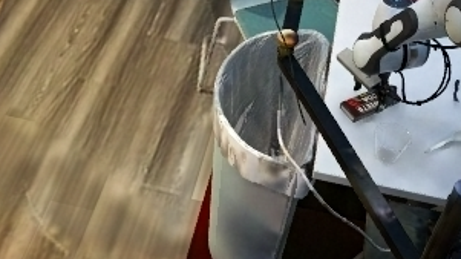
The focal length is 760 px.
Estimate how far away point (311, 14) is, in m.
2.771
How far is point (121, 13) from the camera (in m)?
3.337
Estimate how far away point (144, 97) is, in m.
2.988
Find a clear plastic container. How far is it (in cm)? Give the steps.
Position in the image: (388, 138)
Edges: (392, 122), (392, 162)
Span in pixels = 162 - 122 = 40 px
Physical span ≈ 10.0 cm
Depth = focal length * physical span / span in pixels = 760 * 10.0 / 40 = 190.0 cm
